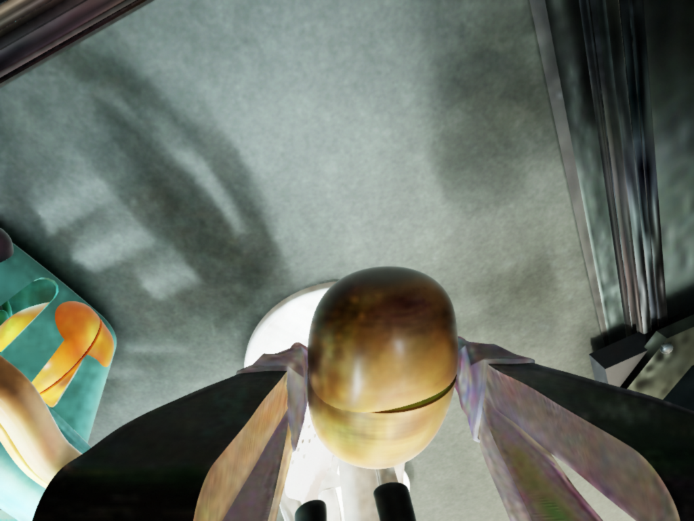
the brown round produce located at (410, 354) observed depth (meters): 0.09
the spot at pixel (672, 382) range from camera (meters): 0.29
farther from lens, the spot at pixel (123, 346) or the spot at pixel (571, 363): spot at pixel (571, 363)
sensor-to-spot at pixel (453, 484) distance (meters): 0.37
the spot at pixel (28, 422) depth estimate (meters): 0.13
